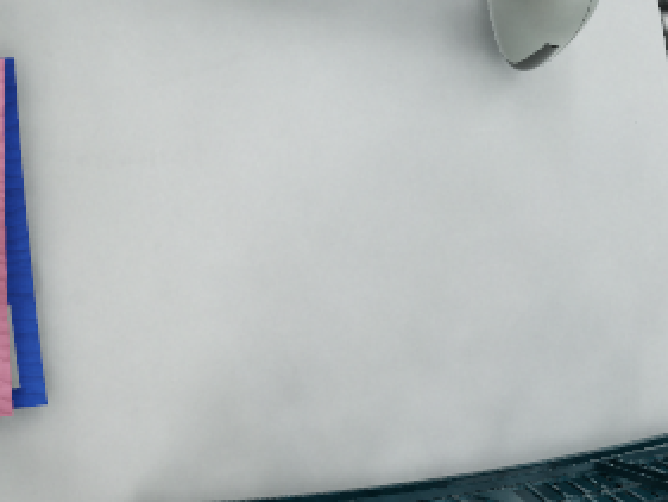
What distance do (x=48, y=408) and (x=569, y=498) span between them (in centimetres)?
20.3

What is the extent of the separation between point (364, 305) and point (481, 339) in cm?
5.9

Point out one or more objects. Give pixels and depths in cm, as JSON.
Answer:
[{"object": "flat blue rectangle", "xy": [22, 362], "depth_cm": 23.8}]

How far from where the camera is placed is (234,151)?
278mm

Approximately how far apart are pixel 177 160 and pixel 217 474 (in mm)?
115

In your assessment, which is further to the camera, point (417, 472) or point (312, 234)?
point (417, 472)

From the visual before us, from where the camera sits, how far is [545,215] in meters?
0.344

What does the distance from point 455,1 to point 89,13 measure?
160 mm

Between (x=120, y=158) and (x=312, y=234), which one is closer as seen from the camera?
(x=120, y=158)

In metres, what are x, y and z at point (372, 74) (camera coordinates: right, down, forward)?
(0.016, -0.070, 0.305)

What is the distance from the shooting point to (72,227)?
0.826 ft

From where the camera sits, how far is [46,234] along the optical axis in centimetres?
24.8

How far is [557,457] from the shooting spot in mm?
343

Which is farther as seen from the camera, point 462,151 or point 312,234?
point 462,151

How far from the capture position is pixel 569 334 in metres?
0.350

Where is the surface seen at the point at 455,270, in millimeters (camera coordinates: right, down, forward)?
(50, 8, 321)

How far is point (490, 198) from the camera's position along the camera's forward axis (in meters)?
0.330

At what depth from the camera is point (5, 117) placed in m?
0.236
